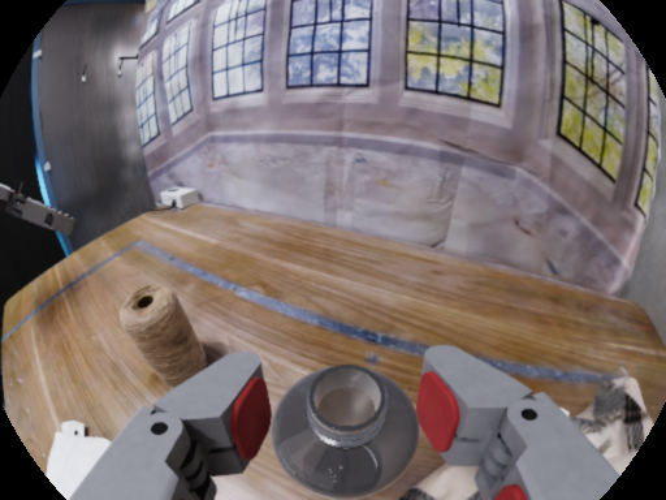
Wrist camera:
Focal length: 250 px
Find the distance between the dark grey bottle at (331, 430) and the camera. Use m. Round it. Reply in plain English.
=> Looking through the camera, the dark grey bottle at (331, 430) is about 0.06 metres away.
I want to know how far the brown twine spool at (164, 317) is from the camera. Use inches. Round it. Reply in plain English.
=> From the lens, the brown twine spool at (164, 317) is about 7 inches away.
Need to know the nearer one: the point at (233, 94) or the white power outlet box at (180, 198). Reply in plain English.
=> Looking at the point at (233, 94) and the white power outlet box at (180, 198), what sits nearer the lens is the point at (233, 94).
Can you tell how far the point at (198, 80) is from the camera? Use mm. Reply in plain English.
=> The point at (198, 80) lies at roughly 503 millimetres from the camera.
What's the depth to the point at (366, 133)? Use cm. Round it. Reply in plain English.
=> In camera coordinates, the point at (366, 133) has a depth of 43 centimetres.
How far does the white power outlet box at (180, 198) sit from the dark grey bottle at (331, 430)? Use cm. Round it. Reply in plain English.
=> The actual distance between the dark grey bottle at (331, 430) and the white power outlet box at (180, 198) is close to 80 centimetres.
